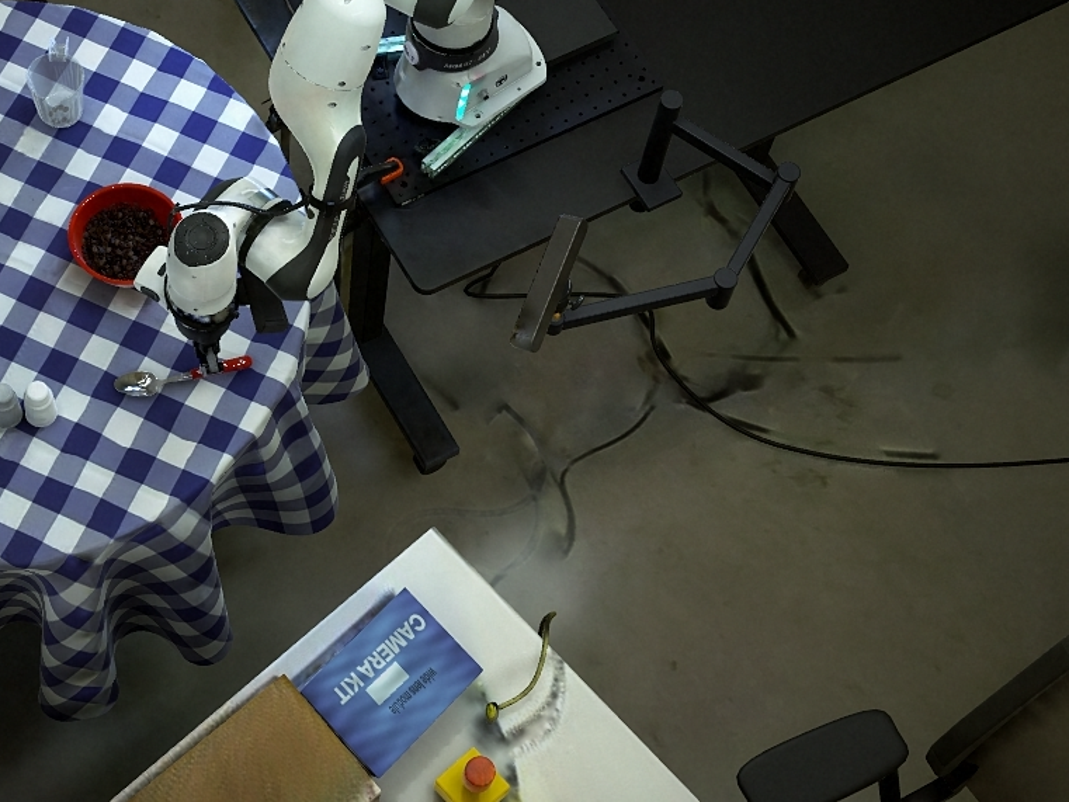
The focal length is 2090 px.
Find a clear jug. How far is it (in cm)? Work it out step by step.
Location: (63, 70)
Edge pixels: (46, 53), (72, 124)
Size in the image = sqrt((72 - 46)^2 + (124 - 53)^2) = 76 px
Physical size: about 10.9 cm
Depth = focal length * physical size / size in the image = 2090 * 10.9 / 76 = 299.8 cm
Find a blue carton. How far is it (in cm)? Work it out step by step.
Location: (385, 674)
Edge pixels: (350, 640), (431, 724)
Size in the image = sqrt((431 - 350)^2 + (724 - 640)^2) = 117 px
Physical size: about 14.8 cm
Depth = focal length * physical size / size in the image = 2090 * 14.8 / 117 = 264.4 cm
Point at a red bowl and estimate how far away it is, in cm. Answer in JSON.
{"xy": [146, 194], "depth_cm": 295.4}
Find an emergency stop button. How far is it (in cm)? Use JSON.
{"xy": [465, 781], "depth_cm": 258.0}
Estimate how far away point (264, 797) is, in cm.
255.7
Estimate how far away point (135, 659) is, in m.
3.482
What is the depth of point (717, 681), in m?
3.509
